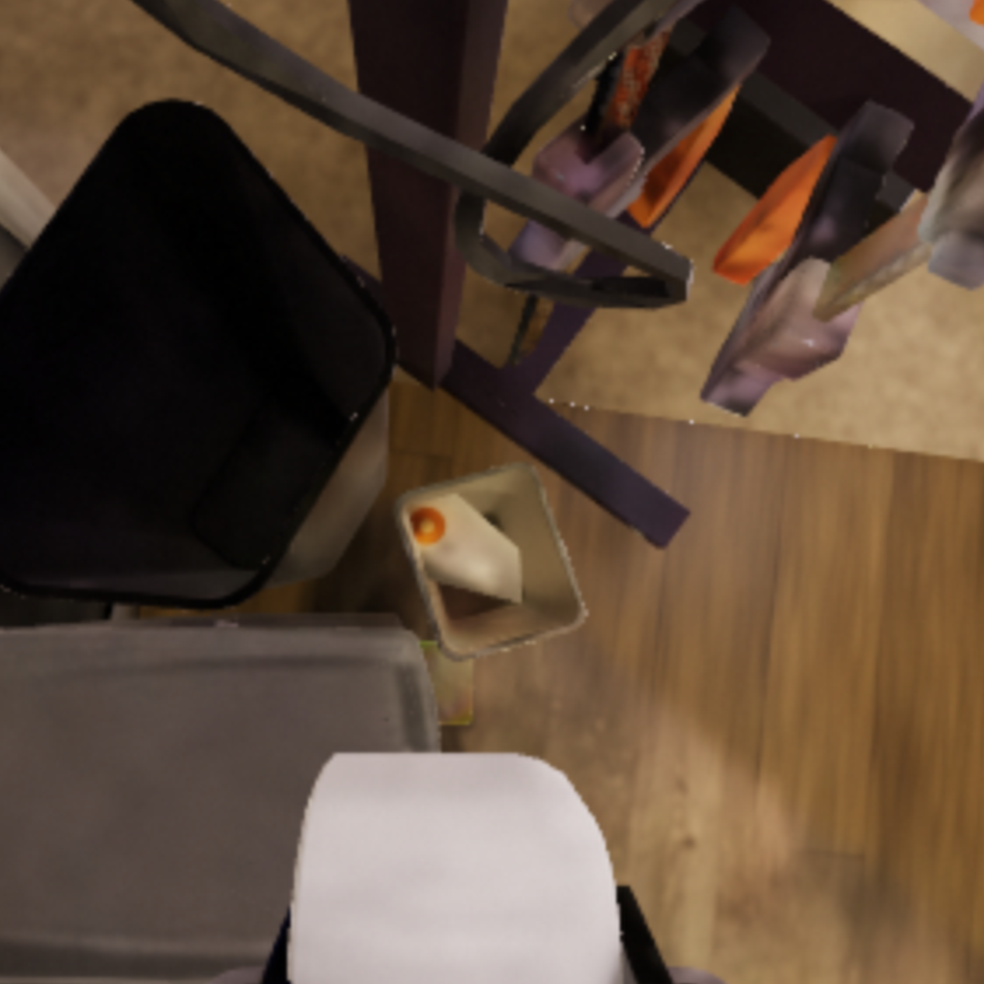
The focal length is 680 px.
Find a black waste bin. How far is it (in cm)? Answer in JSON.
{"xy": [54, 467], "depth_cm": 70.3}
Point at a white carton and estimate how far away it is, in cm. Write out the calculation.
Pixel: (481, 562)
Edges: (451, 493), (479, 591)
Size in pixels = √((479 − 451)² + (591 − 493)²) = 102 px
Actual size ≈ 12.4 cm
Depth = focal length × actual size ÷ size in pixels = 680 × 12.4 ÷ 102 = 82.7 cm
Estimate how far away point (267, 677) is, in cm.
44.7
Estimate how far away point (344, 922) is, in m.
0.131
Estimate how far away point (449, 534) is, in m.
0.825
